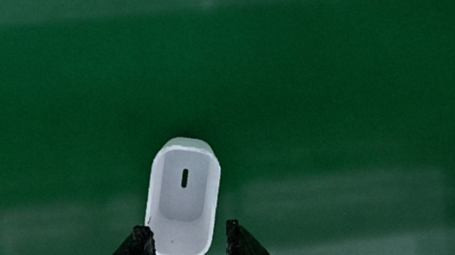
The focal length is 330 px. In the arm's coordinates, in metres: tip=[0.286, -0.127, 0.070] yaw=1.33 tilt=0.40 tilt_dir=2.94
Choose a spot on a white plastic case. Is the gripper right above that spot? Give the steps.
White plastic case: pixel (189, 240)
Where the gripper would land: (190, 185)
Error right in the image ≈ -0.001 m
Error up in the image ≈ -0.019 m
Image right, in the arm's axes = (cos(yaw), sin(yaw)) = (cos(1.33), sin(1.33)) = (0.238, 0.971)
Image up, in the arm's axes = (-sin(yaw), cos(yaw)) = (-0.971, 0.238)
Move = error right × image right + error up × image up = -0.001 × (0.238, 0.971) + (-0.019) × (-0.971, 0.238) = (0.018, -0.005) m
Target = tip + move = (0.286, -0.127) + (0.018, -0.005) = (0.304, -0.132) m
Length of the move = √(0.018² + (-0.005)²) = 0.019 m
Lined up (within 0.02 m)? 0.019 < 0.02, so yes
